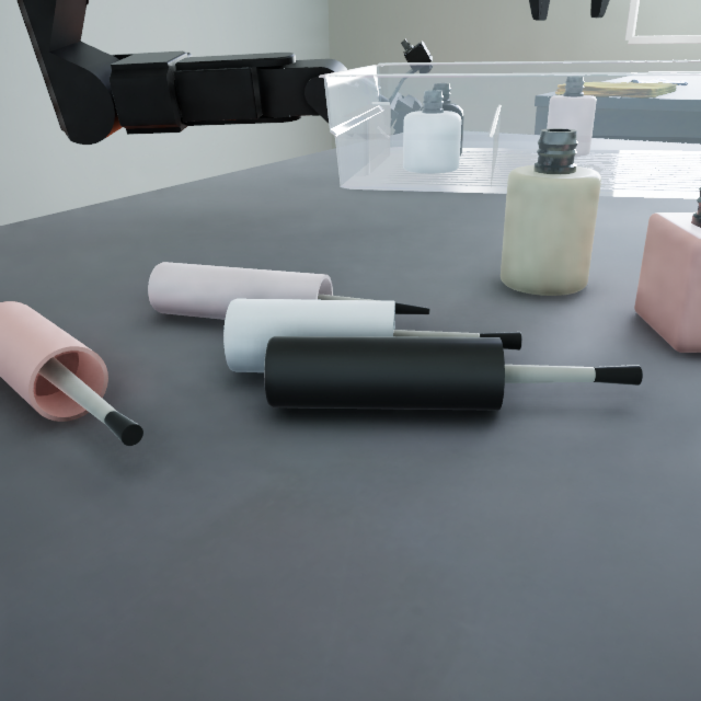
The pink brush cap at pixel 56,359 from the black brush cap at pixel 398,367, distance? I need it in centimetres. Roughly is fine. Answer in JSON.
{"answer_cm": 8}
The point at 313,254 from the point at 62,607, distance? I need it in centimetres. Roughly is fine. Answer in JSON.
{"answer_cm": 19}
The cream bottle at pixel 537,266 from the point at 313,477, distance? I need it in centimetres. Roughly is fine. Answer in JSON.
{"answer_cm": 12}
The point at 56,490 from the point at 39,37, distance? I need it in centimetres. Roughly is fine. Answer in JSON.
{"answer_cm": 88}
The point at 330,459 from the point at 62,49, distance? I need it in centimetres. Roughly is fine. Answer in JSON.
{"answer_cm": 91}
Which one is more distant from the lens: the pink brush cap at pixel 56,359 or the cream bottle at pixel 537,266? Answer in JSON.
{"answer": "cream bottle"}
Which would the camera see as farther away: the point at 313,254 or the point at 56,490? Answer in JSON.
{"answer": "point at 313,254"}
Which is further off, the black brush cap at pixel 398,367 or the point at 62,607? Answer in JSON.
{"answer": "black brush cap at pixel 398,367"}
